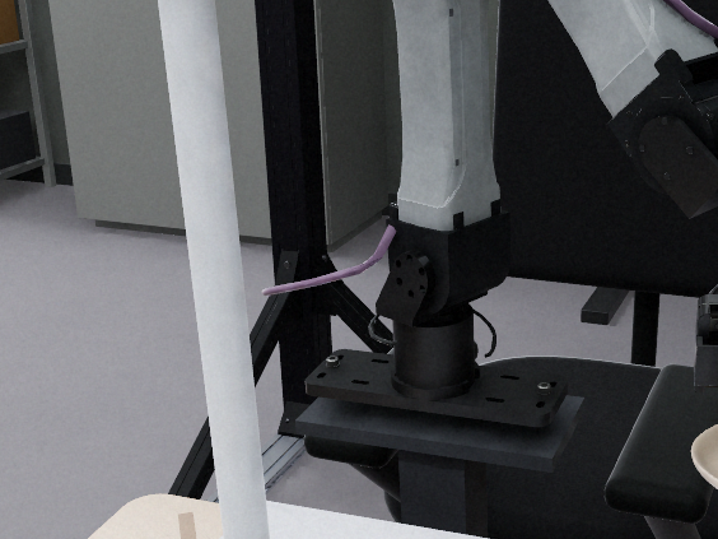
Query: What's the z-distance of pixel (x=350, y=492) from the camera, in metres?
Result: 2.2 meters.
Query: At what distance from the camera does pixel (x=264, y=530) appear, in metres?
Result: 0.5 meters.
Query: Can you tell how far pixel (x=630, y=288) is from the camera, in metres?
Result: 1.6 meters.
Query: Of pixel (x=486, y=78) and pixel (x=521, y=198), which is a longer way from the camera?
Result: Pixel (x=521, y=198).
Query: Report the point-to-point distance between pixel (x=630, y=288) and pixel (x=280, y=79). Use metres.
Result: 0.9 meters.
